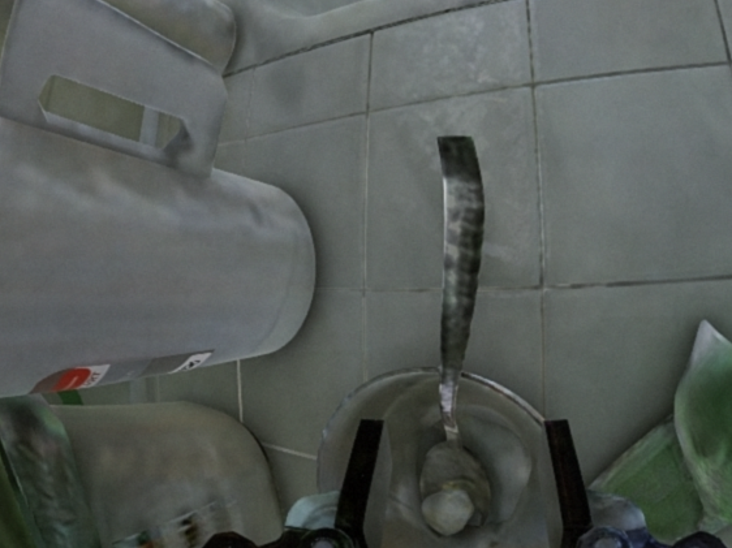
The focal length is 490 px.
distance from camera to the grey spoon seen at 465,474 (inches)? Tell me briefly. 9 inches or so.
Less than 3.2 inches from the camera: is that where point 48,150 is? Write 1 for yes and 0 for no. 0
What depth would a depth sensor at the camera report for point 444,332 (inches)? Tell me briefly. About 7 inches from the camera.
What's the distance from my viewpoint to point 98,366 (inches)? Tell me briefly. Estimated at 8 inches.
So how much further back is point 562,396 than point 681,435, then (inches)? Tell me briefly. Roughly 2 inches farther from the camera.
